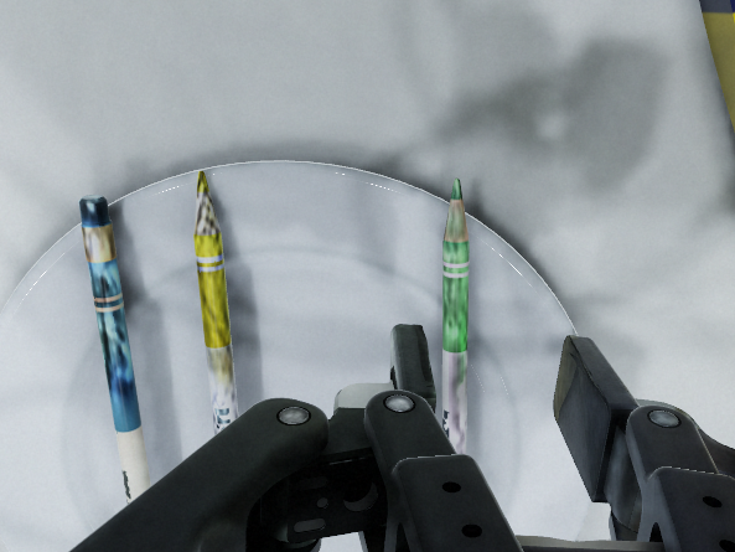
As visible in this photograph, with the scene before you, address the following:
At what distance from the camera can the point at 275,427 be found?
0.114m

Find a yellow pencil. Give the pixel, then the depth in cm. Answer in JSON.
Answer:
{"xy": [217, 316], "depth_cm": 19.3}

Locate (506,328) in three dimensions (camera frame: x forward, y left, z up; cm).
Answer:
(20.2, -4.1, -1.5)

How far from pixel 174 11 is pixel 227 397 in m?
0.106

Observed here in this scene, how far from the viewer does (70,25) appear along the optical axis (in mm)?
183

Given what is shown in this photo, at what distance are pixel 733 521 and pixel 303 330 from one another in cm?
13.9

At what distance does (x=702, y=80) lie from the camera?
7.27 inches

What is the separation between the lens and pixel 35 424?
21.5 cm

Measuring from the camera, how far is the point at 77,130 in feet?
0.632

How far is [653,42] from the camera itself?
182 millimetres

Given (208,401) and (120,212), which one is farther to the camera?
(208,401)

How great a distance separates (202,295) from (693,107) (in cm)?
14.6

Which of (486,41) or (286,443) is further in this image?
(486,41)

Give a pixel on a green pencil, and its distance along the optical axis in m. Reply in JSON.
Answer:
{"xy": [451, 407], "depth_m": 0.200}

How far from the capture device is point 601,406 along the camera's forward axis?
0.446 ft

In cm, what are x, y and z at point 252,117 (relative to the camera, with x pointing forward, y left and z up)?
(19.1, 3.2, 4.4)

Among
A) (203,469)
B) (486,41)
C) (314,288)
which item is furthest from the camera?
(314,288)

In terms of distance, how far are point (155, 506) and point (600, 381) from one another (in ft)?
0.293

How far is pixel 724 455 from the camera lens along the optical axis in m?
0.121
